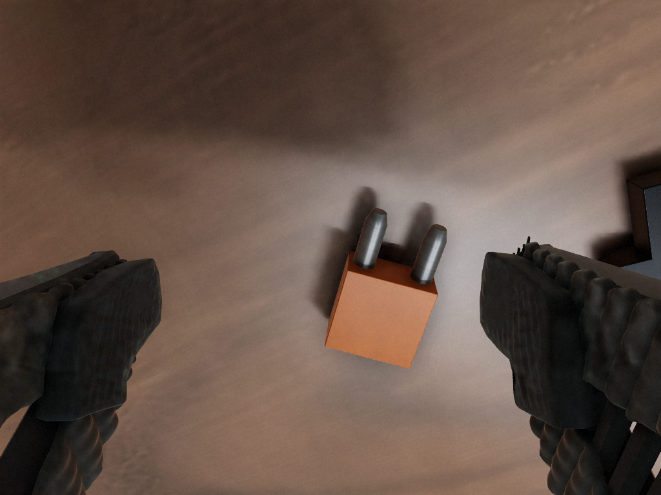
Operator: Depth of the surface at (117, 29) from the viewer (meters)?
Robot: 0.109 m
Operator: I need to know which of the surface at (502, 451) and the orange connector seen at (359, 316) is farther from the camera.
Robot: the surface at (502, 451)
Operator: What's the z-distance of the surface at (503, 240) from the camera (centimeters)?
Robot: 12.0 cm
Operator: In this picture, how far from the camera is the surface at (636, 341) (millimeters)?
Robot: 46 mm
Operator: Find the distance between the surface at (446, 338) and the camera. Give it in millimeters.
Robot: 132 mm
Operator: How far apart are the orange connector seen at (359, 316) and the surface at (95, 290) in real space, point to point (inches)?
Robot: 2.7 in
